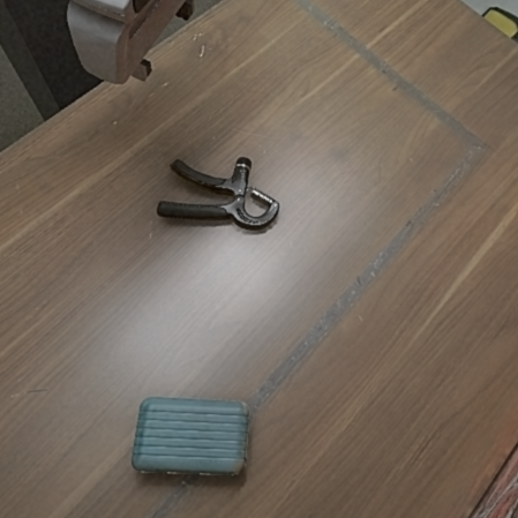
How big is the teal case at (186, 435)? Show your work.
True size ≈ 11.8 cm
Opposite edges: (135, 433), (247, 439)
Apparent size = √((247 - 135)² + (439 - 433)²) = 112 px
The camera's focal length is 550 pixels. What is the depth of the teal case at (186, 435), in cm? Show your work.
Depth = focal length · true size / apparent size = 550 · 11.8 / 112 = 57.9 cm
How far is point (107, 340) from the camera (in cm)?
64.9
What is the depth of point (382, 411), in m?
0.66
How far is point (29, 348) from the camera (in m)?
0.63
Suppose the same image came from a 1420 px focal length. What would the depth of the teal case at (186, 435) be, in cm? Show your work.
Depth = focal length · true size / apparent size = 1420 · 11.8 / 112 = 149.6 cm
